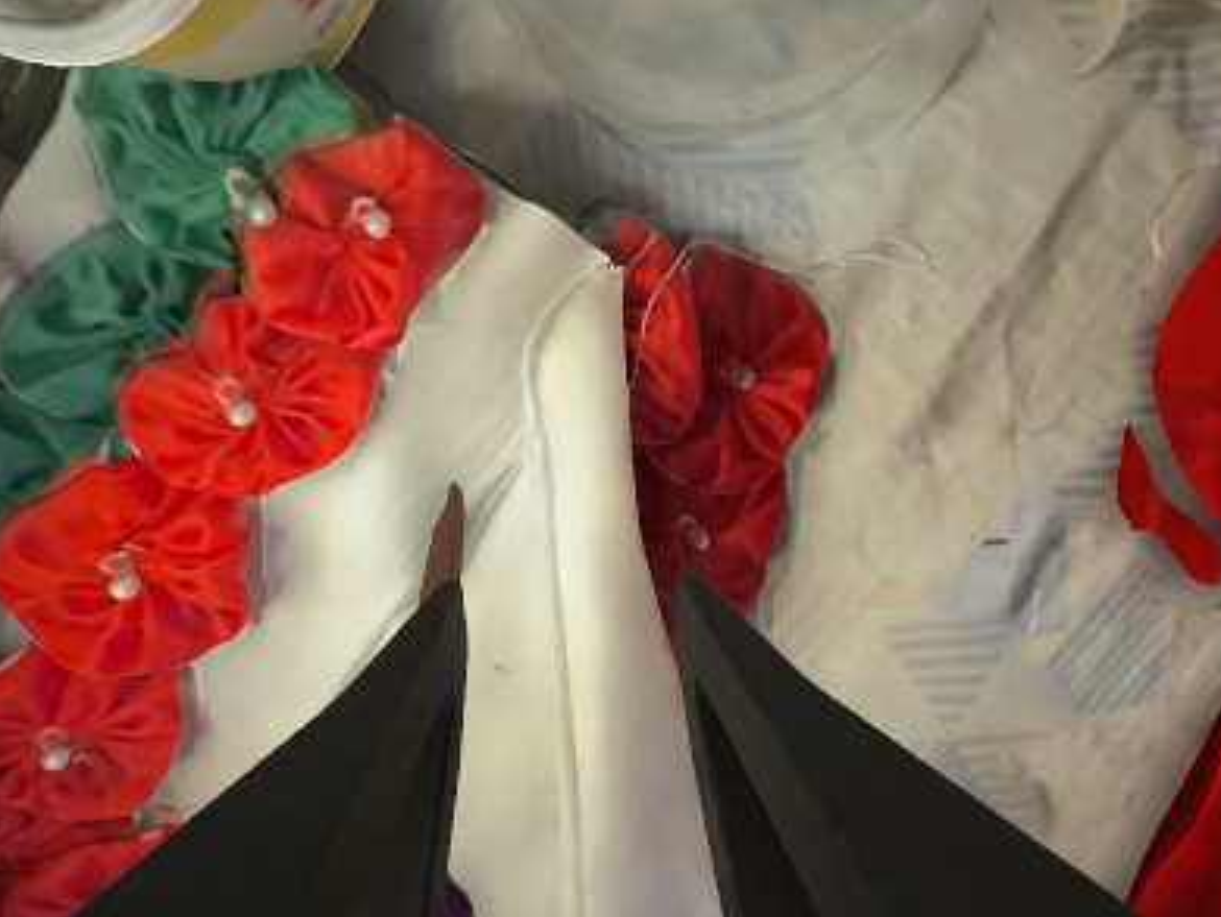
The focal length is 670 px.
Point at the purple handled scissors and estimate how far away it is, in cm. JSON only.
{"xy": [449, 546], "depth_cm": 18.2}
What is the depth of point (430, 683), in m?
0.08
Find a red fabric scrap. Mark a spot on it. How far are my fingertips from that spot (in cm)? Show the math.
Where the fingertips would meet: pixel (570, 608), depth ≈ 10.6 cm
Red fabric scrap: pixel (1131, 502), depth ≈ 20.7 cm
Ahead = object depth − fingertip depth = 20.7 − 10.6 = 10.1 cm
Right of the fingertips ≈ 17.4 cm
Down from the fingertips ≈ 0.3 cm
Total distance = √(ahead² + right² + down²) = √(10.1² + 17.4² + 0.3²) = 20.1 cm
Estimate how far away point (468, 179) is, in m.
0.16
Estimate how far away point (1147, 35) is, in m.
0.20
